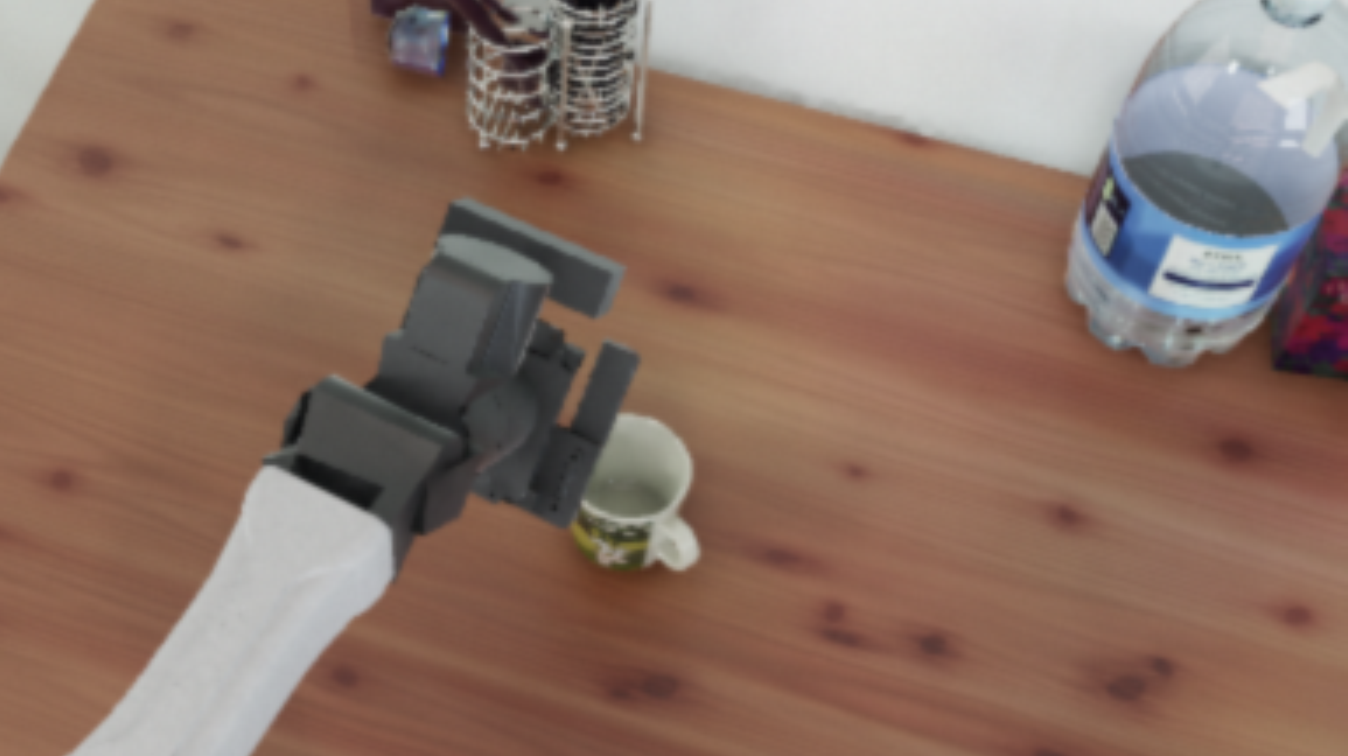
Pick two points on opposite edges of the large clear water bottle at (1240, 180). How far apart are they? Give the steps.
Actual span ~ 14.3 cm
Opposite edges: (1116, 119), (1319, 220)
Span in the image = sqrt((1319 - 1116)**2 + (220 - 119)**2) = 227 px
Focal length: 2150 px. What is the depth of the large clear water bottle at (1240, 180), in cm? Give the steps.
Distance from the camera = focal length * actual span / span in the image = 2150 * 14.3 / 227 = 135.4 cm
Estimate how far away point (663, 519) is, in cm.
137.1
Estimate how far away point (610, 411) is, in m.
1.119
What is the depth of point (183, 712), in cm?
88.1
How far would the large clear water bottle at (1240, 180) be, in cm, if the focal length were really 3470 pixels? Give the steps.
Distance from the camera = focal length * actual span / span in the image = 3470 * 14.3 / 227 = 218.6 cm
